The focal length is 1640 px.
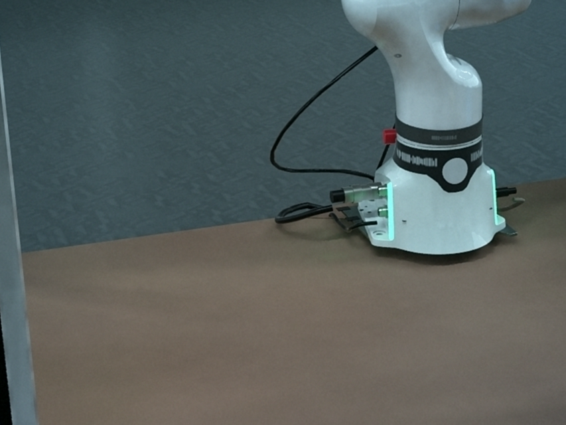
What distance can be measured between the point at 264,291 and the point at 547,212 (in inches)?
18.18

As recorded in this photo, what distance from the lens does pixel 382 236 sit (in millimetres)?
2160

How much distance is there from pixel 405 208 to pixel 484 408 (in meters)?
0.435

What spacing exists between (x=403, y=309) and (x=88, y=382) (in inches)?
15.92

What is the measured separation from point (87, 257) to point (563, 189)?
2.282 feet

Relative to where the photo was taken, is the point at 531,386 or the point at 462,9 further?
the point at 462,9

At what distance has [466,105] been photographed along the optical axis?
6.799 feet

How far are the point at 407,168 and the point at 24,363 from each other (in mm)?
1180

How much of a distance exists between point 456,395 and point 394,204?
1.341ft

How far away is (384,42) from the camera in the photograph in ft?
6.666

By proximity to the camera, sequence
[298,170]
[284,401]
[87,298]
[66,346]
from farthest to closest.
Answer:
[298,170] > [87,298] > [66,346] > [284,401]

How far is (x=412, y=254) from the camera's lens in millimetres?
2172

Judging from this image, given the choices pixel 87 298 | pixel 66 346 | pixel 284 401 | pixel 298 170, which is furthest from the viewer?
pixel 298 170

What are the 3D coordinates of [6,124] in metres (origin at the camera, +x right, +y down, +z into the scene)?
(-0.158, -0.050, 0.937)

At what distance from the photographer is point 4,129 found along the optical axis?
3.072 feet

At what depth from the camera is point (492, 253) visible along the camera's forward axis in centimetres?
216.2

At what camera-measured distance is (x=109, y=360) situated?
1.901 metres

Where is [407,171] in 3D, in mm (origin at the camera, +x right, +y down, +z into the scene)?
(161, -53, 2116)

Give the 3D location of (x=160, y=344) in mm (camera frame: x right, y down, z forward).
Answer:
(-144, 155, 1938)

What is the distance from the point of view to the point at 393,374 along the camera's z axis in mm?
1837

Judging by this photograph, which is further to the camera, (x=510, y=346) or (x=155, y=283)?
(x=155, y=283)

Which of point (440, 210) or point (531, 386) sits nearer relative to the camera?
point (531, 386)

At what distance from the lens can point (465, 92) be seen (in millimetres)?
2066
